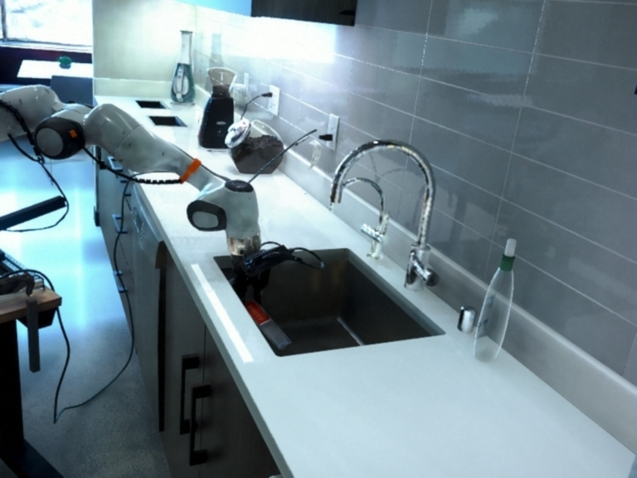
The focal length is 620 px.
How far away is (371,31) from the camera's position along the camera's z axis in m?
1.875

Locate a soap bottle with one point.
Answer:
(488, 352)

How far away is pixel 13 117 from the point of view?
4.995 feet

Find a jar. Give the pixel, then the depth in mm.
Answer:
(240,131), 2442 mm

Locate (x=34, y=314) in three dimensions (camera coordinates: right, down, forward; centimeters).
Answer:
(-72.8, 19.2, 159.9)

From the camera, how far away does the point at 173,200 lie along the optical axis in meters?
2.096

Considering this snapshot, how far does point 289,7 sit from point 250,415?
4.068 feet

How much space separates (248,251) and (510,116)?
69.8 cm

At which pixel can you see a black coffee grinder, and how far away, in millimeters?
(218, 122), 2797 millimeters

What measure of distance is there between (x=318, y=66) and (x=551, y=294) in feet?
4.293

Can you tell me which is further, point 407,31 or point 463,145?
point 407,31

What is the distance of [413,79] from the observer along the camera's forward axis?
1679 mm

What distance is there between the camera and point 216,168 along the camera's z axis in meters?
2.525

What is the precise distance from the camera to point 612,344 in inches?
44.45

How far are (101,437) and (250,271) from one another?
1.148m

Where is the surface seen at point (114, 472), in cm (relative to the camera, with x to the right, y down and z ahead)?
(-67.9, 77.9, 208.2)

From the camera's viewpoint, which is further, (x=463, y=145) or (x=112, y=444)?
(x=112, y=444)

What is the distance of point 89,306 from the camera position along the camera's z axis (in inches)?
122.60

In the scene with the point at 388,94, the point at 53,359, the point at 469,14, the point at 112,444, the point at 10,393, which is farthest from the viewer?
the point at 53,359

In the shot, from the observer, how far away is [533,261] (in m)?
1.300
